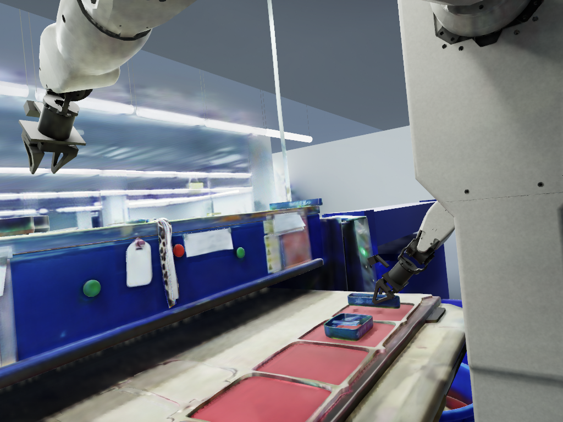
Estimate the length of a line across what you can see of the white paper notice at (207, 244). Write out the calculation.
True size ≈ 6.5 cm
Endpoints: (206, 230), (209, 252)
Apparent size = √((209 − 206)² + (252 − 230)²) = 22 px
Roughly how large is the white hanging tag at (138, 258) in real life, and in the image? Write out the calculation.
True size ≈ 11.3 cm
Endpoints: (138, 238), (139, 285)
Apparent size = √((139 − 138)² + (285 − 238)²) = 47 px
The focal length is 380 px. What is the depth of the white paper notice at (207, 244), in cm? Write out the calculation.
Depth = focal length × true size / apparent size = 380 × 6.5 / 22 = 112.3 cm
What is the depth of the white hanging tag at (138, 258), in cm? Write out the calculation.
Depth = focal length × true size / apparent size = 380 × 11.3 / 47 = 91.4 cm
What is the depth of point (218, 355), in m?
0.958
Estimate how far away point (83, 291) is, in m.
0.793
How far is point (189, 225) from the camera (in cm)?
104.8
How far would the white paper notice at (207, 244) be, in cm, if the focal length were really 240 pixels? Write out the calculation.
Depth = focal length × true size / apparent size = 240 × 6.5 / 22 = 70.9 cm
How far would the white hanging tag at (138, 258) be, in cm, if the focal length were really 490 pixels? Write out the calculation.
Depth = focal length × true size / apparent size = 490 × 11.3 / 47 = 117.8 cm
